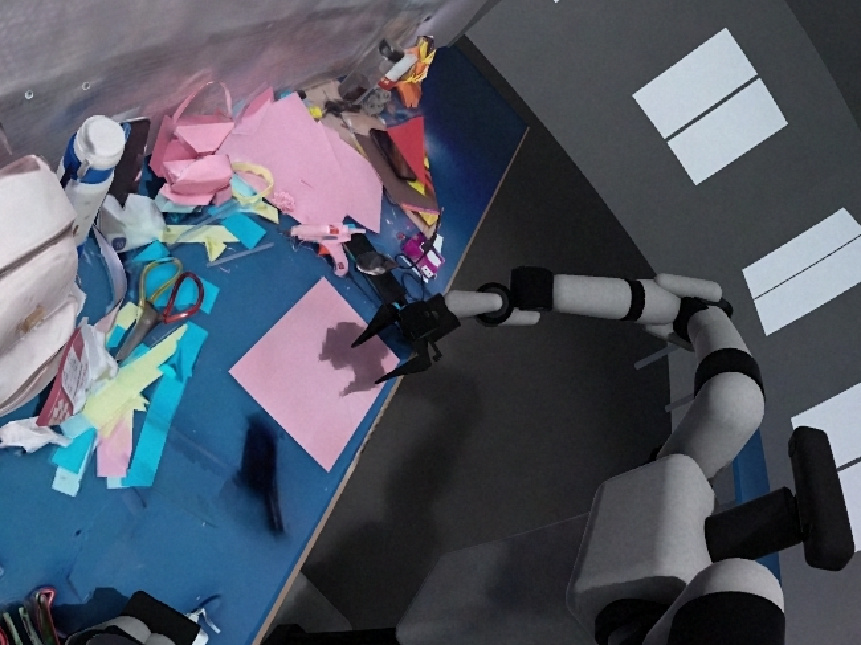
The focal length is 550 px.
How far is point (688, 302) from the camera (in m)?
0.745
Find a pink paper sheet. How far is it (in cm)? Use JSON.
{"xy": [323, 411], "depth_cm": 84.3}
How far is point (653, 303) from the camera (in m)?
0.756
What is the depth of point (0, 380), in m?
0.416
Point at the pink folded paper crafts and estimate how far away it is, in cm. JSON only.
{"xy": [203, 137], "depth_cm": 78.0}
